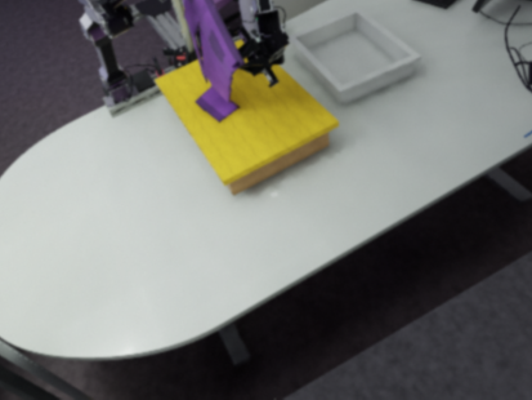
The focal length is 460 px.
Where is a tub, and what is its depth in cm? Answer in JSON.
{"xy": [357, 72], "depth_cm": 150.1}
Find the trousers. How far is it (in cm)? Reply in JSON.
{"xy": [215, 57], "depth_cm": 115.4}
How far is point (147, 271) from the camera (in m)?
1.173
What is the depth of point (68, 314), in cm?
113.8
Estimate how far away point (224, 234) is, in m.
1.202
